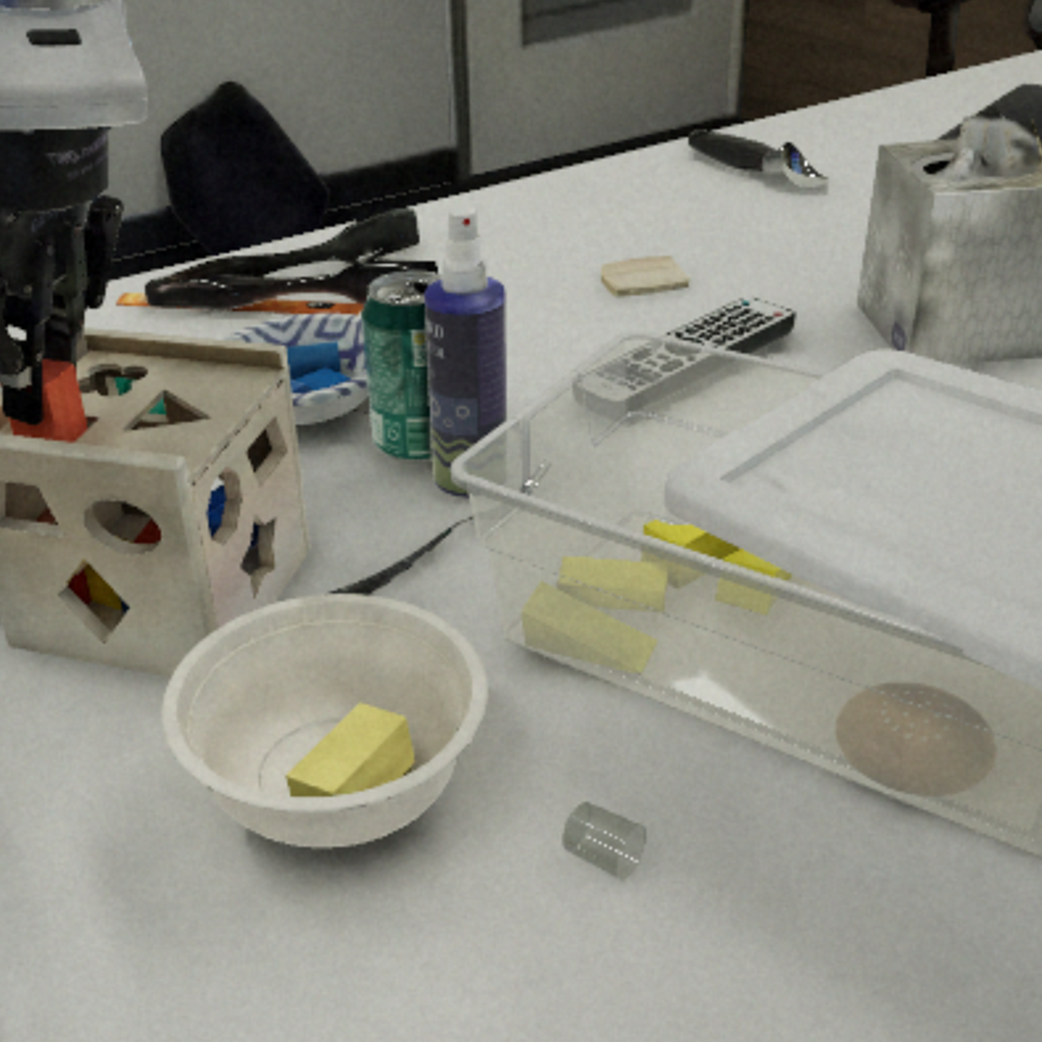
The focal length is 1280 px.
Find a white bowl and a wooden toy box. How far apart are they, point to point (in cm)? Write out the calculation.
White bowl: pixel (222, 729), depth ~ 65.0 cm
Wooden toy box: pixel (188, 447), depth ~ 67.3 cm
Offset in the image plane ~ 14.6 cm
Depth offset = 67.3 - 65.0 = 2.3 cm
Total distance = sqrt(offset in the image plane**2 + depth offset**2) = sqrt(14.6**2 + 2.3**2) = 14.8 cm
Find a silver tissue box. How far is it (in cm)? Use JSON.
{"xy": [969, 257], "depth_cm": 90.1}
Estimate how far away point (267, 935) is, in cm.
56.6
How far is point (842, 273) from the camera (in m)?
1.101
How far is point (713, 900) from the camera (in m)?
0.562
